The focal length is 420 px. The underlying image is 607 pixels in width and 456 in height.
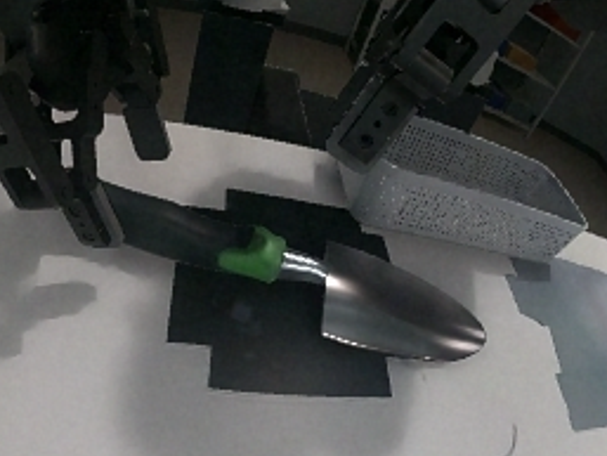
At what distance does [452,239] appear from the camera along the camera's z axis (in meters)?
0.33

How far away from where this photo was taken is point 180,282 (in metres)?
0.23

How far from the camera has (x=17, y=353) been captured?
16.4 cm

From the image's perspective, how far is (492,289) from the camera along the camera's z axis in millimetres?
318

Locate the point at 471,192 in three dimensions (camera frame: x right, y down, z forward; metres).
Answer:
(0.123, -0.028, 0.292)

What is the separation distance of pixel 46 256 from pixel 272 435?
0.528 feet

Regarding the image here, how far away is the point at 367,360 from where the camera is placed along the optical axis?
0.757 ft

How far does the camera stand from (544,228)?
330 mm

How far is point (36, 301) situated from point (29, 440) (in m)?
0.08

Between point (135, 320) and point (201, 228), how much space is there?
0.200ft

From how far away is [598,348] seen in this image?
31.7cm

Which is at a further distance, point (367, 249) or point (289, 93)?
point (289, 93)

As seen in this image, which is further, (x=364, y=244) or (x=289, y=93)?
(x=289, y=93)

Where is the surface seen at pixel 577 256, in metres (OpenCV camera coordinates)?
(0.323, 0.024, 0.422)

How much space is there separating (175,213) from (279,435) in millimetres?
127

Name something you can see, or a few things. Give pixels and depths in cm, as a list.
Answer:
- grey plastic basket [542, 235]: 33.7 cm
- garden trowel [362, 317]: 23.1 cm

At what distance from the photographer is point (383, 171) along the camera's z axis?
0.28 metres
